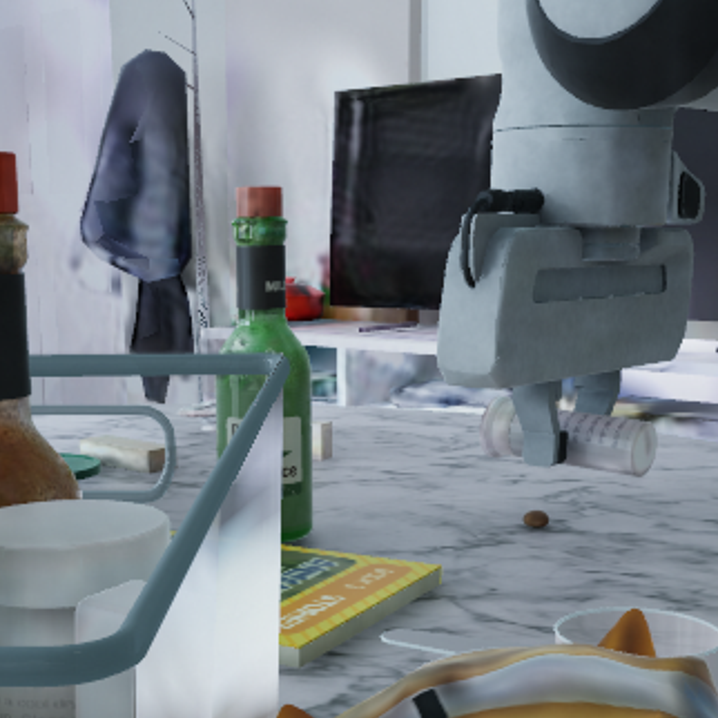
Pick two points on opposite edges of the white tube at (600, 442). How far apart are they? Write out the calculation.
Real size ≈ 4.4 cm
Opposite edges: (568, 438), (655, 450)
Size in pixels = √((655 − 568)² + (450 − 438)²) = 88 px
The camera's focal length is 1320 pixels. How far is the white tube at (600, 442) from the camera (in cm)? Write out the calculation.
Depth = focal length × real size / size in pixels = 1320 × 4.4 / 88 = 66.0 cm
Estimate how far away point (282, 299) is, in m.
0.657
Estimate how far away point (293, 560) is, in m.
0.604
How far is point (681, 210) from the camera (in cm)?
68.4
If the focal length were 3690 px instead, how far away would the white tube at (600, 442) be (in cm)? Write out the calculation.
Depth = focal length × real size / size in pixels = 3690 × 4.4 / 88 = 184.5 cm
